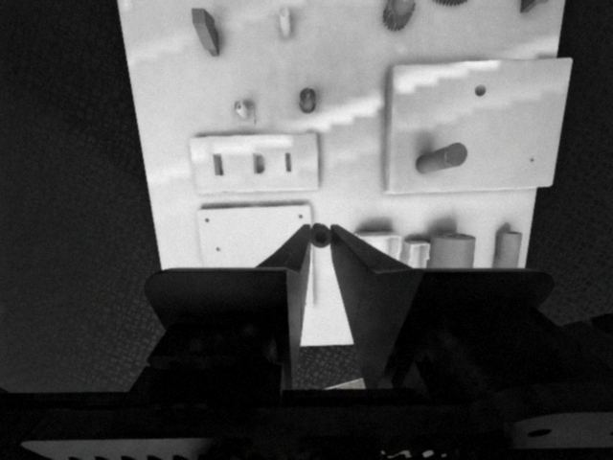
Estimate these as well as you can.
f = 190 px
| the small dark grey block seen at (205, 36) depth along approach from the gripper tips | 4.2 inches. |
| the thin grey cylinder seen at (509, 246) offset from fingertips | Right: 7.5 inches, down: 1.8 inches, forward: 2.0 inches. |
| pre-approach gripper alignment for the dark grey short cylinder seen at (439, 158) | Right: 3.6 inches, up: 1.4 inches. |
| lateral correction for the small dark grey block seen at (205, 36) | Left. |
